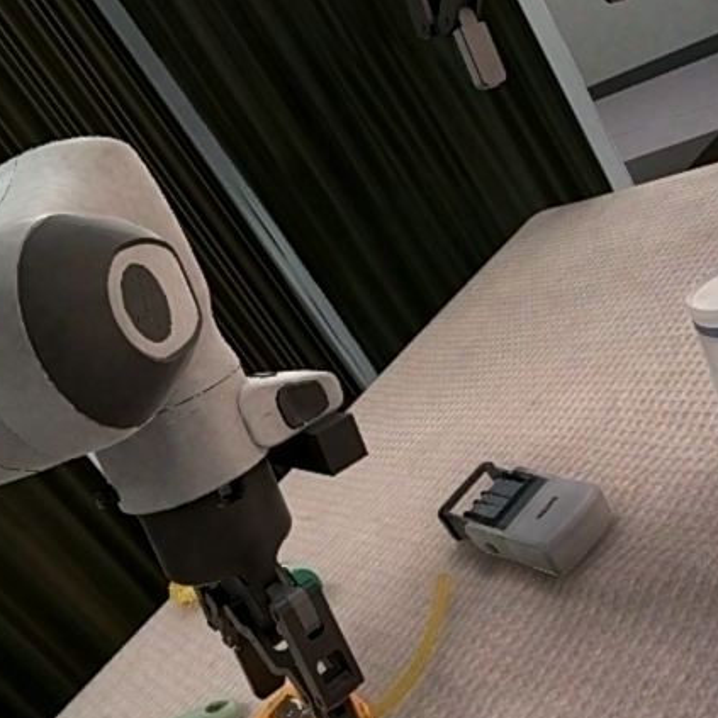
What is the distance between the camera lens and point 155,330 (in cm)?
29.2

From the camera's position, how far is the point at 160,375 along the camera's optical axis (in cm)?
28.9

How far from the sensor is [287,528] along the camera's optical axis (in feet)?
1.326

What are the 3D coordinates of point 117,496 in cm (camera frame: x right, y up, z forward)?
(-12.2, -6.9, 37.7)

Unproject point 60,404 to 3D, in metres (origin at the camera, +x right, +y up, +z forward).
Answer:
(-0.104, -0.016, 0.260)

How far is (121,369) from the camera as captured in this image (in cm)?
27.1

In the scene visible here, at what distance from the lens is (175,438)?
358mm

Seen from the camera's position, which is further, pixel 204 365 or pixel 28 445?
pixel 204 365

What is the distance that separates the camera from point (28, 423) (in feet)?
0.867

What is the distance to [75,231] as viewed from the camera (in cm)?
27.6

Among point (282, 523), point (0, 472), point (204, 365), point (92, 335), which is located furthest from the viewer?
point (282, 523)

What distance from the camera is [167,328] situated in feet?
0.988

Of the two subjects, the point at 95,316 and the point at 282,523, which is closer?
the point at 95,316

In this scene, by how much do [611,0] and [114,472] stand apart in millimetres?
342

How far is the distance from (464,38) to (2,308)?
1.082 ft

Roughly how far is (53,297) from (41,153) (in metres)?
0.110

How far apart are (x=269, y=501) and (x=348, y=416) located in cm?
6.1
